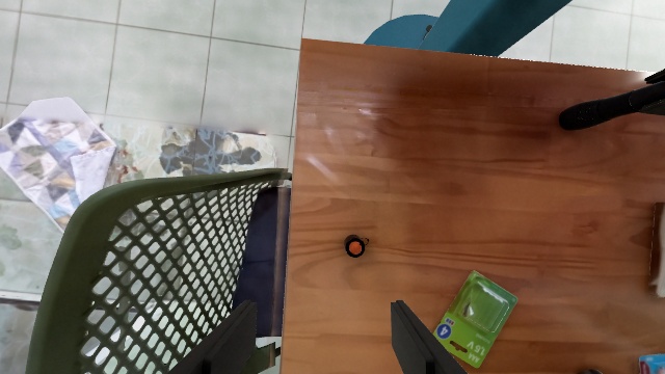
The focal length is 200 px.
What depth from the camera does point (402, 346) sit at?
88 millimetres

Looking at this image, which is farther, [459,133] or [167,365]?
[167,365]

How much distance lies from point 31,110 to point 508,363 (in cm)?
195.0

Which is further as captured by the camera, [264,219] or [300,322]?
[264,219]

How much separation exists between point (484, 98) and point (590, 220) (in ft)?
0.81

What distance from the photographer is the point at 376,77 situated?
285 mm

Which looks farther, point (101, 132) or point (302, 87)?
point (101, 132)

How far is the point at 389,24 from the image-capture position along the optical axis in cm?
77.4

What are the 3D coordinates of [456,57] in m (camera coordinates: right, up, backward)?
(0.183, 0.191, -0.291)

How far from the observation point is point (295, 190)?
28.0 cm

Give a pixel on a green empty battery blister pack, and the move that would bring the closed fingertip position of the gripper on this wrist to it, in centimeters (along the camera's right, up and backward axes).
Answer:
[480, 309], offset (21.3, -9.9, -17.2)

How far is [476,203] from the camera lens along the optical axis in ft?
0.96

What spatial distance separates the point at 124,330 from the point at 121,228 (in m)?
0.17

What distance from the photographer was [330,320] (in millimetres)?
281

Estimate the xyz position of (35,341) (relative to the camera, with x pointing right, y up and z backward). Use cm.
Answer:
(-31.6, -16.5, -21.0)

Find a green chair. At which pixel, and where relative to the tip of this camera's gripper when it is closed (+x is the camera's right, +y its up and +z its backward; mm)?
[75,283], offset (-292, -37, -121)

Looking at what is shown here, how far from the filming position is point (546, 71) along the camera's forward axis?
297mm

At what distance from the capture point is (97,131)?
0.96 m

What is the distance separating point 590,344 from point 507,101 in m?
0.39
